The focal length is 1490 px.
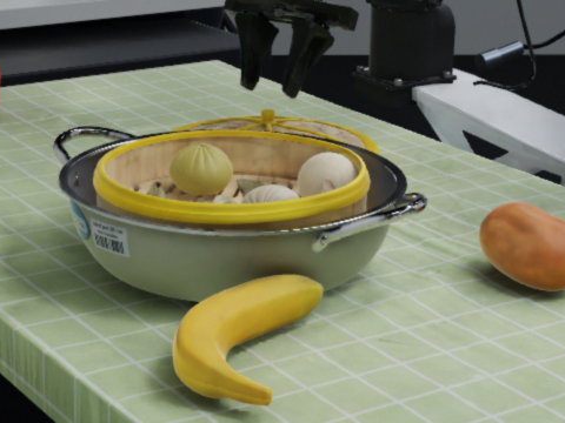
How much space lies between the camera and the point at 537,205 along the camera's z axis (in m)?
1.376

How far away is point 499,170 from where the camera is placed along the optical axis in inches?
58.10

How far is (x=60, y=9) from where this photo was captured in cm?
226.5

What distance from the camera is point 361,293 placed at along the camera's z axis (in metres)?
1.155

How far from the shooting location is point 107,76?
5.942 feet

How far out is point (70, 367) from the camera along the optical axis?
3.320 feet

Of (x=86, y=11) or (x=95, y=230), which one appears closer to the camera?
(x=95, y=230)

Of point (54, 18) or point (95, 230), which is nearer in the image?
point (95, 230)

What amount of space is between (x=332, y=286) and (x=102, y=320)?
17.8cm

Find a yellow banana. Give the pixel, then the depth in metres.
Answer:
(265, 315), 1.050 metres

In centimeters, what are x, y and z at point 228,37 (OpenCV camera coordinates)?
(-8.7, -28.4, 242.3)

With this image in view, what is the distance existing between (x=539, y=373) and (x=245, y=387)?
8.43 inches

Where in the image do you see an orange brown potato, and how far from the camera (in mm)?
(537, 237), 1143 mm

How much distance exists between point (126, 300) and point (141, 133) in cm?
47.3

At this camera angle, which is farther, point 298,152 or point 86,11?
point 86,11

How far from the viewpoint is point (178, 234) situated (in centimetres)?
107.9

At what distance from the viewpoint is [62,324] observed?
3.547 feet

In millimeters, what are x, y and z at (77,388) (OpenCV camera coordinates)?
(-138, 119, 998)

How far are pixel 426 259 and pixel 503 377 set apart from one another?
0.234 meters

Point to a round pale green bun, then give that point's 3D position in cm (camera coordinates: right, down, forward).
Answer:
(210, 162), at (-5.9, -4.0, 122.3)
